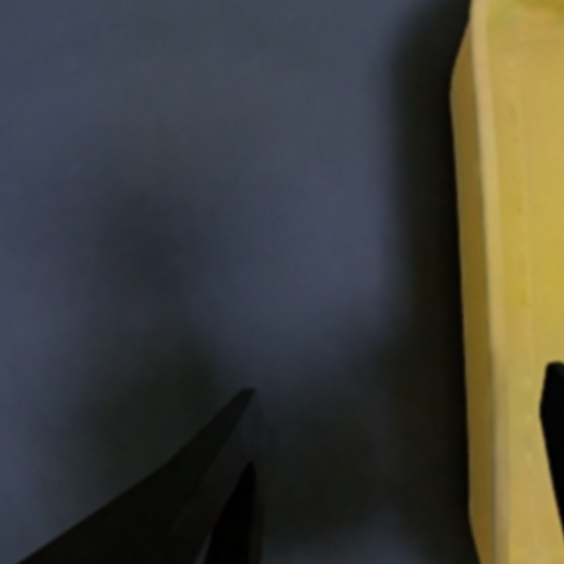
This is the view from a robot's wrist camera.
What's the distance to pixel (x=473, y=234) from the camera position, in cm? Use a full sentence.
The z-distance from the camera to pixel (x=473, y=234) is 15.6 centimeters.
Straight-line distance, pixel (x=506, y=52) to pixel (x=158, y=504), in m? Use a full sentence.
The segment joining pixel (x=506, y=52) and pixel (x=158, y=504) has a length of 0.191 meters.
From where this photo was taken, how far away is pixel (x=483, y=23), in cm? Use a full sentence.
Seen from the camera, pixel (x=483, y=23) lies at a depth of 12.6 centimeters.
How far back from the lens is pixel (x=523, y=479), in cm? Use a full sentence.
The estimated depth of pixel (x=523, y=479) from the camera is 19.7 centimeters.
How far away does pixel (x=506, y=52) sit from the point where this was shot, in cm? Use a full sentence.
The range from the camera to pixel (x=506, y=52) is 19.0 centimeters.
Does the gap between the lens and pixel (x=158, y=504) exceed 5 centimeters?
yes
